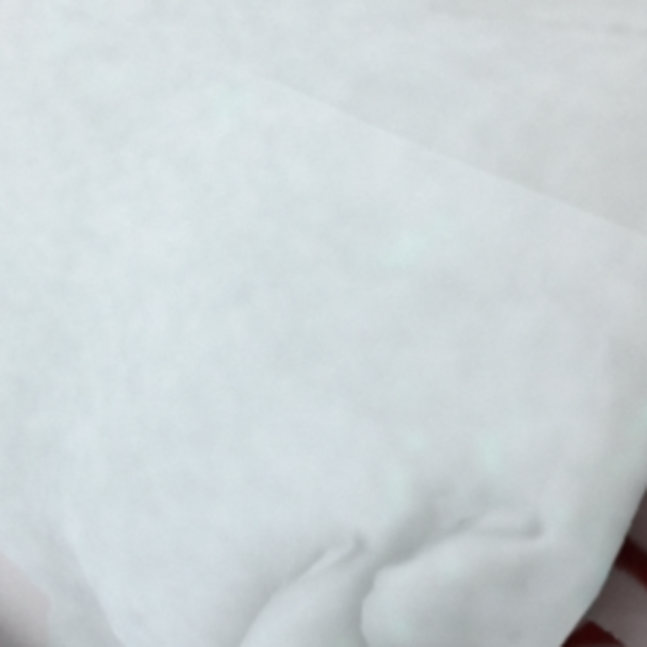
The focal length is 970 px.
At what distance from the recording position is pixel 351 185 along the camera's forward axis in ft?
0.268

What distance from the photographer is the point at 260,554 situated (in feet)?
0.239

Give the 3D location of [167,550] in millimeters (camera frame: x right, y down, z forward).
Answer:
(-13, 19, 78)

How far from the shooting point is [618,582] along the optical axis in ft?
0.295

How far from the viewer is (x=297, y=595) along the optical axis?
0.065 m

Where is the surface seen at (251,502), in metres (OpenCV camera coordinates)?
(-0.006, 0.014, 0.075)

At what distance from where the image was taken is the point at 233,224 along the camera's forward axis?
87mm

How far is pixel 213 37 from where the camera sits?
3.81 inches

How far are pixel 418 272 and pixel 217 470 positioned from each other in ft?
0.073

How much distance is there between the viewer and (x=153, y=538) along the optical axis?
0.259ft

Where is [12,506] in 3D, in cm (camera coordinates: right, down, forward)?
(-3.3, 1.9, 9.9)

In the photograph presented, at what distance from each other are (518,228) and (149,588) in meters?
0.041

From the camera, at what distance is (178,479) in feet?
0.260

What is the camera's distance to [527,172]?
75mm

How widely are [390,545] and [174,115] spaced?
5.1 cm
